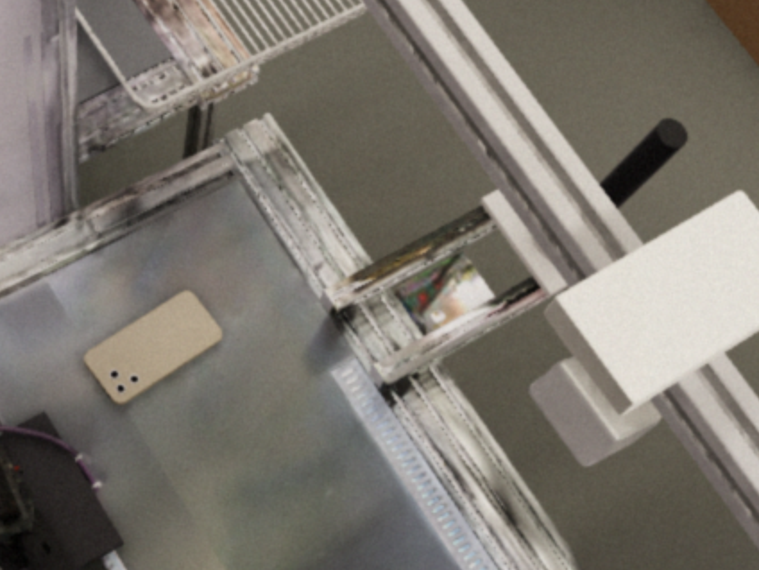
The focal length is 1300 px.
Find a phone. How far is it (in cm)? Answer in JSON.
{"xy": [122, 370], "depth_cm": 154.0}
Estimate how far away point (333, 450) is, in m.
1.550
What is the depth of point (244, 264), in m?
1.615
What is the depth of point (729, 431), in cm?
59.3
